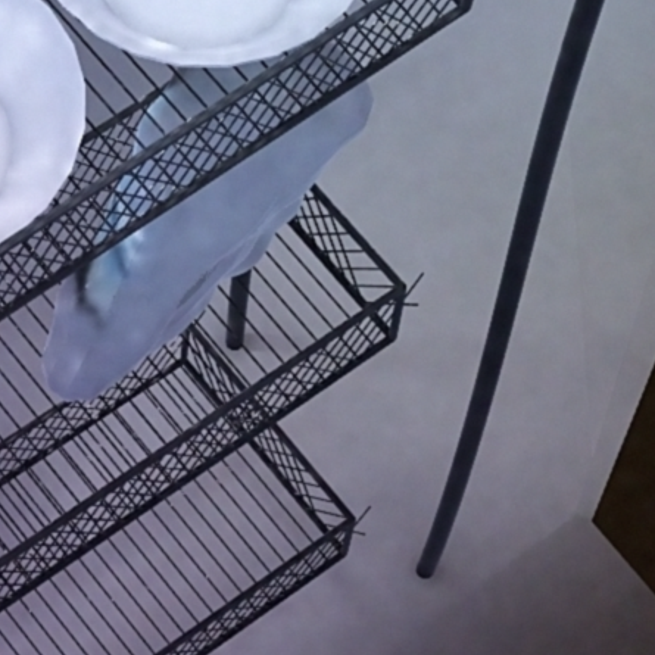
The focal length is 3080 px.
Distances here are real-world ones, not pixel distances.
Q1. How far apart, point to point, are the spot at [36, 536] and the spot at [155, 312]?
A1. 0.13m.

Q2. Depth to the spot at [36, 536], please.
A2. 1.60m.

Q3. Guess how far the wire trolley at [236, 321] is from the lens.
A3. 2.22m.

